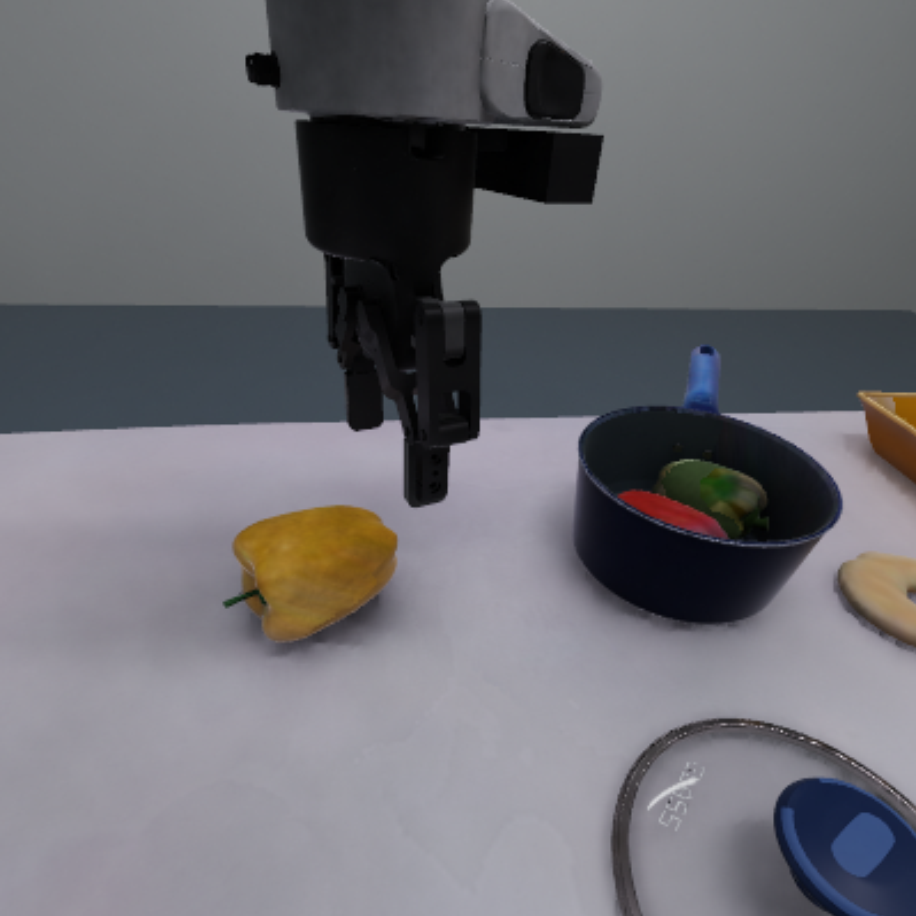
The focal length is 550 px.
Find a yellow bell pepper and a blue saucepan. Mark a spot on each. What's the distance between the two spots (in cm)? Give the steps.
Yellow bell pepper: at (329, 565), depth ≈ 32.4 cm
Blue saucepan: at (653, 563), depth ≈ 34.9 cm
Offset in the image plane ≈ 19.9 cm
Depth offset = 34.9 - 32.4 = 2.5 cm
Straight-line distance = √(offset in the image plane² + depth offset²) = √(19.9² + 2.5²) = 20.1 cm
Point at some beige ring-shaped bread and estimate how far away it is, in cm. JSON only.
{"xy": [905, 620], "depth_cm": 37.0}
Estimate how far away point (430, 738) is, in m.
0.304
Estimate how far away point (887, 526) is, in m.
0.479
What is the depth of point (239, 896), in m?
0.241
